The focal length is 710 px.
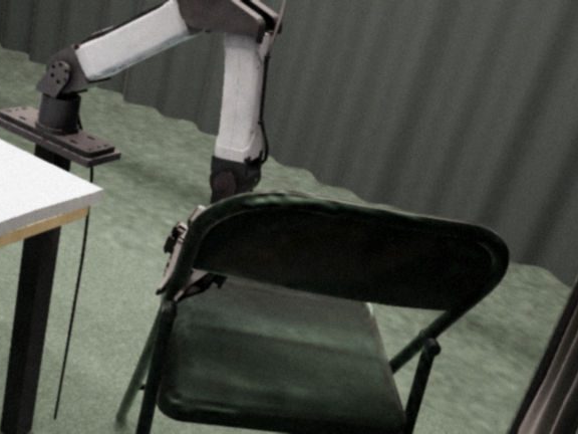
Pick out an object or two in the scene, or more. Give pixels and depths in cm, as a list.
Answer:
- folding chair (237, 353): 108.8 cm

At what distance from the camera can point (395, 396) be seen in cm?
112.0

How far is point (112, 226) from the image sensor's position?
7.530 ft

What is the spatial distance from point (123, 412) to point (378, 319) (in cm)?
97.8

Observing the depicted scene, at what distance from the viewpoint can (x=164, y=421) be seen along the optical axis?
153.2 cm

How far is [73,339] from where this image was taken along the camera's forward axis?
67.26 inches

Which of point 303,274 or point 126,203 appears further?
point 126,203

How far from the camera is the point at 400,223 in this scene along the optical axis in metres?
0.798

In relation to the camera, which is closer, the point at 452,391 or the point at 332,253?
the point at 332,253

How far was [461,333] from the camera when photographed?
2.255m

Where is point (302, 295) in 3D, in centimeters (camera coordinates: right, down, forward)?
(2.4, 14.1, 126.6)

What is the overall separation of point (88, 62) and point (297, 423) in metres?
0.621

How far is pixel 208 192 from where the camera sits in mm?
2765

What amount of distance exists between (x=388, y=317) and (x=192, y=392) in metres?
1.298

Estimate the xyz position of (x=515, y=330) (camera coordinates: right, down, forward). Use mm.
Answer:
(756, 377, 2374)

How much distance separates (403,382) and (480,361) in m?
0.336

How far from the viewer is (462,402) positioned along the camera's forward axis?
1.902 metres

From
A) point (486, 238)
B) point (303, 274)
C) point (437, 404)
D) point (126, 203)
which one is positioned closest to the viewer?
point (486, 238)
